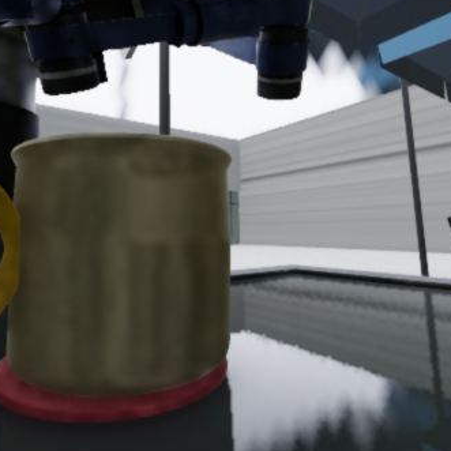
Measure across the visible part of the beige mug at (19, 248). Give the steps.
Actual span: about 7.7 cm
Opposite edges: (19, 144), (19, 378)
Span in pixels = 378 - 144 = 234 px
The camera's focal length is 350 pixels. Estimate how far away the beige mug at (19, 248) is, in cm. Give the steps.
Depth = focal length * actual span / span in pixels = 350 * 7.7 / 234 = 11.5 cm
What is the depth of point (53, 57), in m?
0.351
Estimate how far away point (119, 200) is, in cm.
10.9
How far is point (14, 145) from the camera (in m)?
0.513
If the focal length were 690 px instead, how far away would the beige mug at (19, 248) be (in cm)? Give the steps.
Depth = focal length * actual span / span in pixels = 690 * 7.7 / 234 = 22.7 cm
